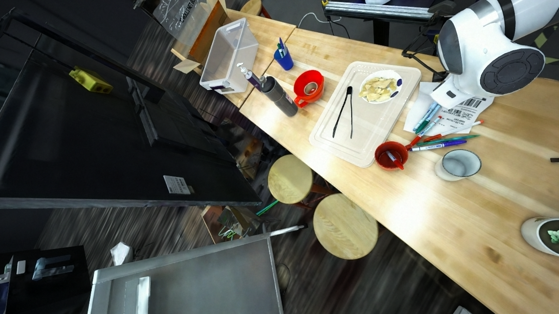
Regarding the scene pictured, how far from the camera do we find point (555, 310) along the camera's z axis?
1.252 feet

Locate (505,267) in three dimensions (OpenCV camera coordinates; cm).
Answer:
(56.2, 27.4, 42.9)

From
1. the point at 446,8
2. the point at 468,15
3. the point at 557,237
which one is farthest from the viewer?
the point at 446,8

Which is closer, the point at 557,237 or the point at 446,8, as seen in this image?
the point at 557,237

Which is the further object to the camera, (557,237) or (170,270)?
(170,270)

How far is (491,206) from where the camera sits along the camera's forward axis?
0.466 meters

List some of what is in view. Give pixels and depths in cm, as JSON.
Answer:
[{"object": "white cylindrical container", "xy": [459, 161], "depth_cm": 51.2}, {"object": "grey bottle", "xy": [279, 94], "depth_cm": 70.7}, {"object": "translucent plastic bin", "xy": [229, 44], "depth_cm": 122.1}]

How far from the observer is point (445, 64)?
37.3 cm

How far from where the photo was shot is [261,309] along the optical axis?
120.8 cm

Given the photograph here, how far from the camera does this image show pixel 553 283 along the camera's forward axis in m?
0.391

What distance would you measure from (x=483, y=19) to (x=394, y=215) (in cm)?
50.5

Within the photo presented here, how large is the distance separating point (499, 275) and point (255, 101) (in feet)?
3.621

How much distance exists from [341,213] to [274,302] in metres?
0.992

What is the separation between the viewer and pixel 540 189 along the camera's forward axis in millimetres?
433

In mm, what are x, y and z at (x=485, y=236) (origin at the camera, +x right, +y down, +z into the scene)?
(546, 210, 458)

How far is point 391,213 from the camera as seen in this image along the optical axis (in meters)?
0.570

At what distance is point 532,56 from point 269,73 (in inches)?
37.30

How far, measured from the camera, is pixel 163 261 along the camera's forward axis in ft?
2.681
